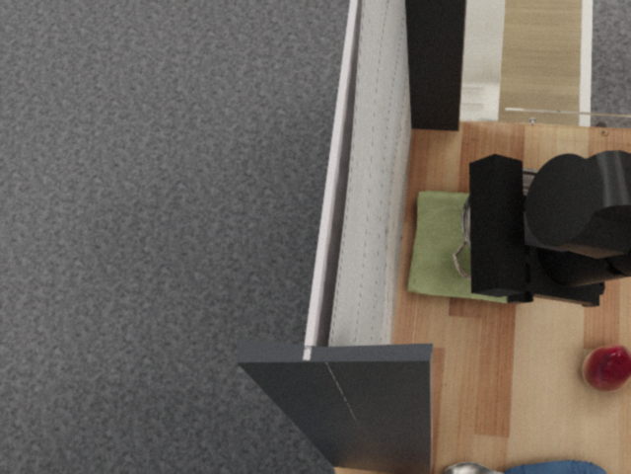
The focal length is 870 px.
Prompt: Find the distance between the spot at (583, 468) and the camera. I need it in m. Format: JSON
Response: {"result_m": 0.729}

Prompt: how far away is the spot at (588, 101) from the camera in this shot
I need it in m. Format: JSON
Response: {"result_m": 0.994}

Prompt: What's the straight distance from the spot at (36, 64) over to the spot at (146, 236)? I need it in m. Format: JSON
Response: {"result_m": 0.445}

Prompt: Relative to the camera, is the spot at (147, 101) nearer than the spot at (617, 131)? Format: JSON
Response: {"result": false}

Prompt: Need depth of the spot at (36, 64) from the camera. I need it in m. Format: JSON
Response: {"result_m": 1.699}

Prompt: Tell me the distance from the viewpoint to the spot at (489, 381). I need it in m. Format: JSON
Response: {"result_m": 0.779}

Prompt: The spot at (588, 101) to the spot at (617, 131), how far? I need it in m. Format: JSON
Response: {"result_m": 0.155}

